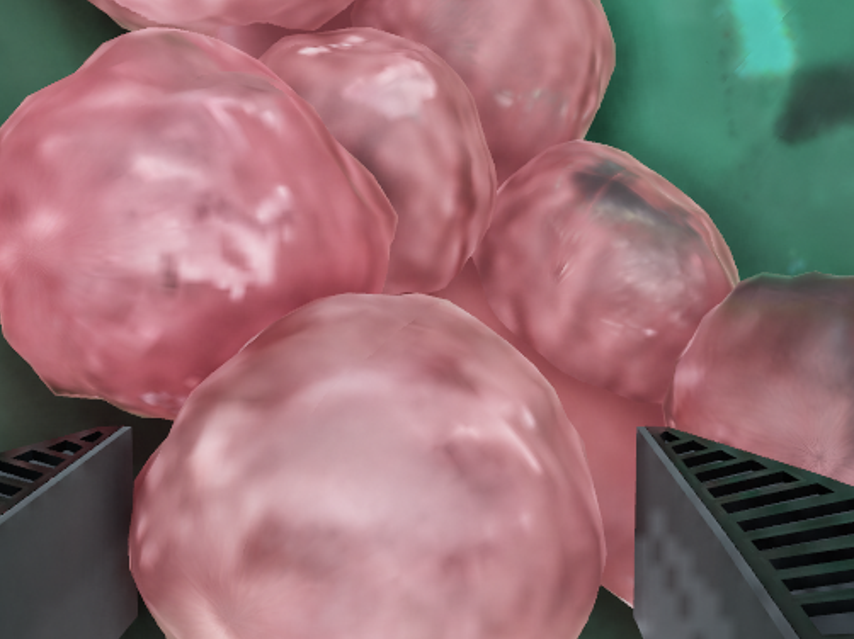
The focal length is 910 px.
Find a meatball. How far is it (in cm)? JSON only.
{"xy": [466, 498], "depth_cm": 10.3}
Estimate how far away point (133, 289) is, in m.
0.122
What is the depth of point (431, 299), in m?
0.129
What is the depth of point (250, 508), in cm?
10.0
